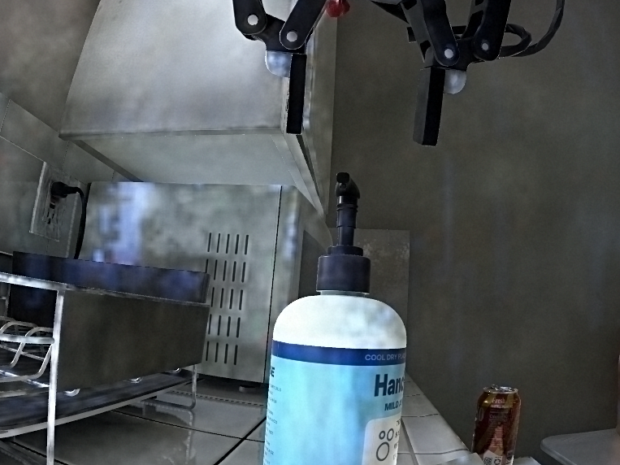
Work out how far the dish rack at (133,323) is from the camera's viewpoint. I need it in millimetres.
About 306 mm.
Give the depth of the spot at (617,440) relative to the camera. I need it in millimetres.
About 834 mm.
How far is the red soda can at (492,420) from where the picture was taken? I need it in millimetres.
About 534 mm.
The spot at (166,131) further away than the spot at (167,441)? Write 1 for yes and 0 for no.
1
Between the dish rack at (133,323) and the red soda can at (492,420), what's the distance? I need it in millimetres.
About 493 mm.
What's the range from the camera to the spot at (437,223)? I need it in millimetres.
About 1145 mm.
